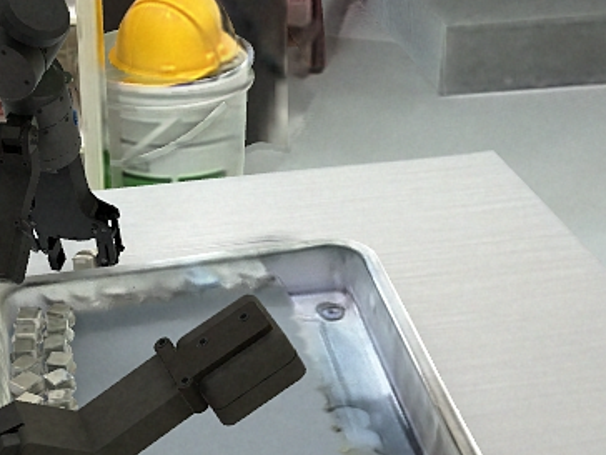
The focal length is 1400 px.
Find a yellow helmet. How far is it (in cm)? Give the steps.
Location: (188, 45)
Edge pixels: (118, 30), (234, 30)
Size in pixels = 234 − 118 = 116 px
Physical size ≈ 21.5 cm
Depth = focal length × physical size / size in pixels = 1400 × 21.5 / 116 = 259.5 cm
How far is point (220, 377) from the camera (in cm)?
56.6
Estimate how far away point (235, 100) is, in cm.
255.3
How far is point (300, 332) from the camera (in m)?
1.190
